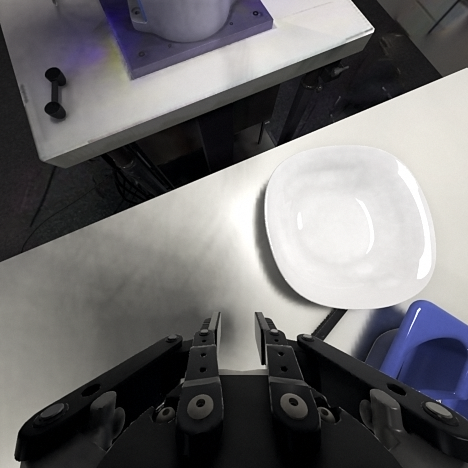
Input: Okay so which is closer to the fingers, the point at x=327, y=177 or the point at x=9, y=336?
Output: The point at x=327, y=177
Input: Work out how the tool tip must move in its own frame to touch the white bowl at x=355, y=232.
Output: 17.5 cm to the right, then 9.4 cm up, then 7.2 cm forward
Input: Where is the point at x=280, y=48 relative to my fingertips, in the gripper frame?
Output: 7.6 cm to the right, then 40.9 cm up, then 6.1 cm forward
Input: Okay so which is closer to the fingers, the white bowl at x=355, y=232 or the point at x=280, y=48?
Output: The white bowl at x=355, y=232
